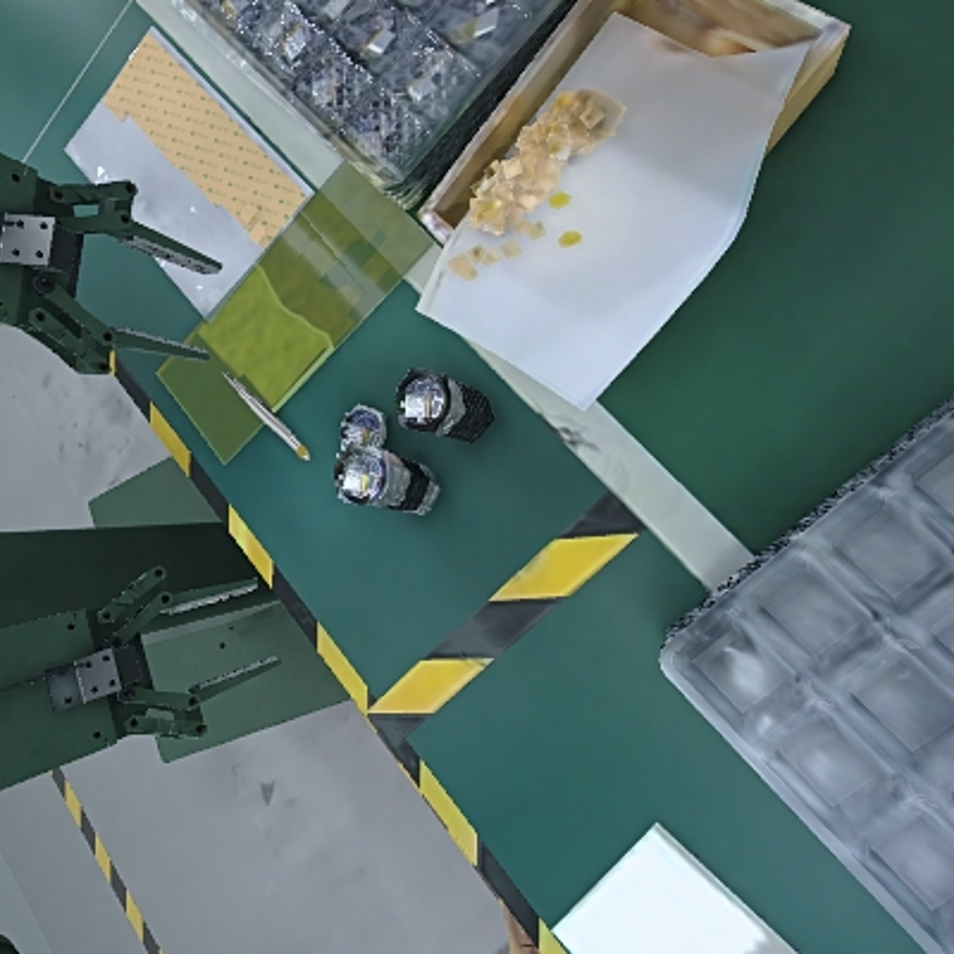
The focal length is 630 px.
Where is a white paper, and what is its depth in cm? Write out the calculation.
Position in the image: (659, 196)
Endpoints: (507, 359), (717, 57)
Size in the image = sqrt((717 - 507)**2 + (359 - 57)**2) = 368 px
True size ~ 25.8 cm
Depth = focal length * true size / size in the image = 630 * 25.8 / 368 = 44.2 cm
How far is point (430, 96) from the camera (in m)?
0.529
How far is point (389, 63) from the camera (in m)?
0.546
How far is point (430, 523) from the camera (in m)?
0.561
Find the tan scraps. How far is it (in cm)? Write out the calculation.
Position in the image: (535, 144)
Endpoints: (467, 226), (608, 94)
Size in the image = sqrt((608 - 467)**2 + (226 - 94)**2) = 193 px
True size ~ 14.2 cm
Depth = focal length * true size / size in the image = 630 * 14.2 / 193 = 46.4 cm
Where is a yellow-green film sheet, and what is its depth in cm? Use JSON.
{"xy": [258, 332], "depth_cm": 62.9}
